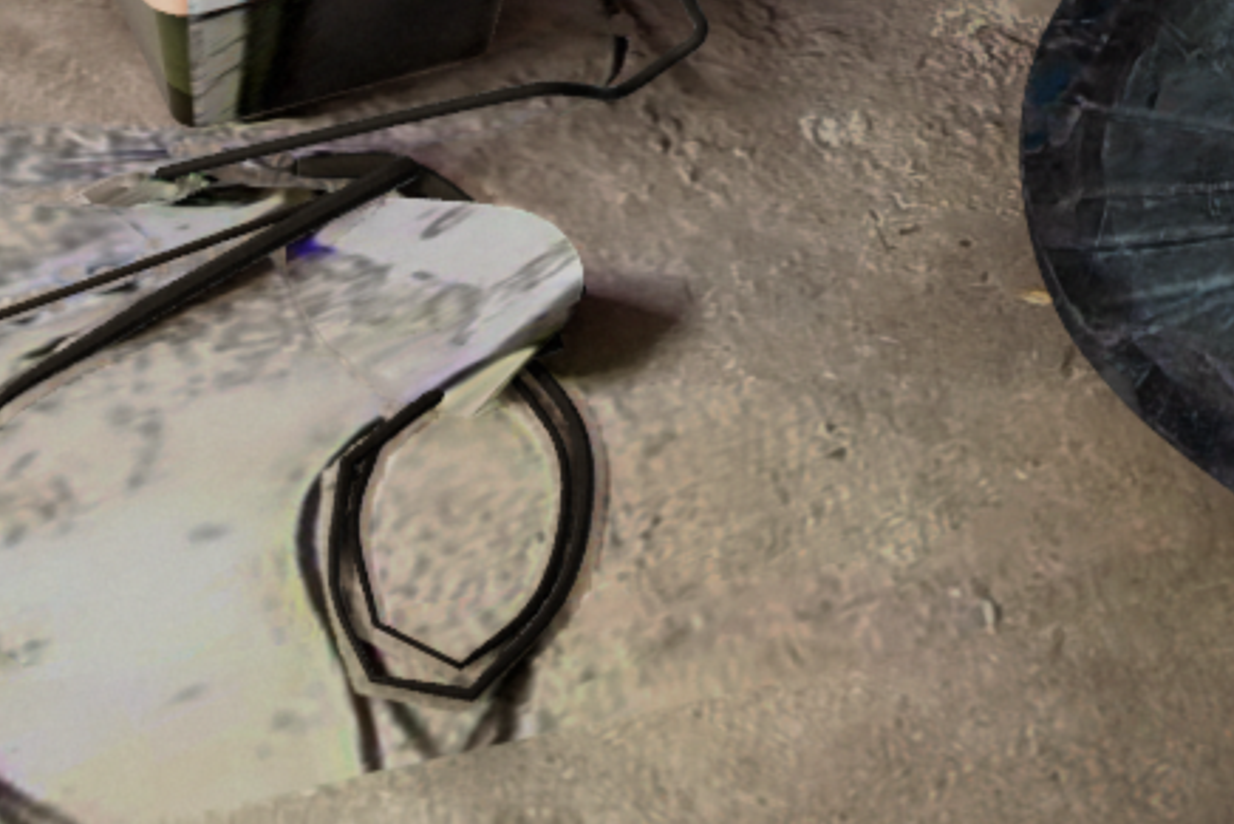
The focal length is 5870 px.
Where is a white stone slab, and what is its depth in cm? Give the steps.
Location: (445, 281)
Endpoints: (348, 364), (506, 207)
Span in the image = √((506 - 348)² + (364 - 207)²) = 223 px
Physical span ≈ 12.9 cm
Depth = focal length × physical span / span in the image = 5870 × 12.9 / 223 = 339.6 cm
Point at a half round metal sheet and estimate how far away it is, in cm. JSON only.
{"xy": [1170, 83], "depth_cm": 341.3}
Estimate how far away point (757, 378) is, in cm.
329.3
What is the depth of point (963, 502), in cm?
323.3
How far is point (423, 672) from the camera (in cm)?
313.7
